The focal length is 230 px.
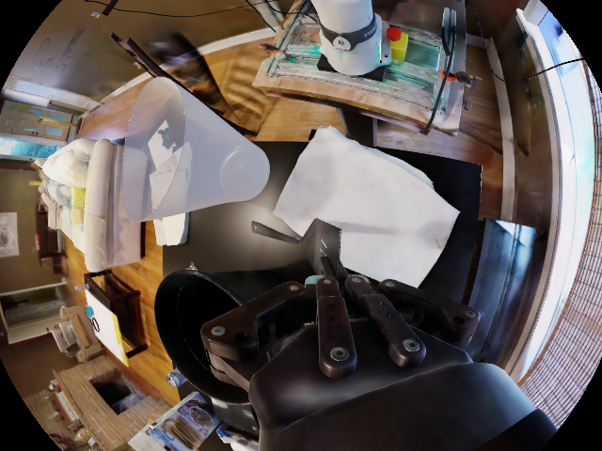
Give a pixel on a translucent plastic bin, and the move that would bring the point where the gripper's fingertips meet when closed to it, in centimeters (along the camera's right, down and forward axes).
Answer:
[167,156], offset (-32.2, -18.8, 27.1)

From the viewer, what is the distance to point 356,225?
49.1 cm

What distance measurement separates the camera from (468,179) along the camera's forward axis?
0.425m

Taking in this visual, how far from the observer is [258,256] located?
0.597 m

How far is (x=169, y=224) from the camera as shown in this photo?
0.668 m

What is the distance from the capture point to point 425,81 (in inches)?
16.64

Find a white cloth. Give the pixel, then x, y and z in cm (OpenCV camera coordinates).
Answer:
(329, 171), at (6.5, -12.3, 50.2)

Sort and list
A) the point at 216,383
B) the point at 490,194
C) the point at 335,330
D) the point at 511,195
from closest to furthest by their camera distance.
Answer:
the point at 335,330 < the point at 216,383 < the point at 511,195 < the point at 490,194

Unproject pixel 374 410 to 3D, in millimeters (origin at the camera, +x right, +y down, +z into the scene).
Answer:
(12, 30, 27)

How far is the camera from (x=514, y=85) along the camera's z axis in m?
0.729

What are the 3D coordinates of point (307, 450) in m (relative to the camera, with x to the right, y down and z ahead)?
(0.001, 0.038, 0.025)

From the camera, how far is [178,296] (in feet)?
1.343

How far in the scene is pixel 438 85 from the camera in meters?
0.405

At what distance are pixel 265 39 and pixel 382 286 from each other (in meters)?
2.010

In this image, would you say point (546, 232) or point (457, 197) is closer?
point (457, 197)

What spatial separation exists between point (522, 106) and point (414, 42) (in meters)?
0.991

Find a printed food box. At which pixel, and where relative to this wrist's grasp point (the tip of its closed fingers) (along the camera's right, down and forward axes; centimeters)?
(192,417), offset (-46.7, 75.9, 45.0)

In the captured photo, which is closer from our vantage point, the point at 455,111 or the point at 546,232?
the point at 455,111

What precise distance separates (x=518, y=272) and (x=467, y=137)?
32.52 inches

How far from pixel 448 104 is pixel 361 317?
23.52 inches

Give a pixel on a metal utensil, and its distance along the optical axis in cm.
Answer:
[334, 233], 14.2 cm
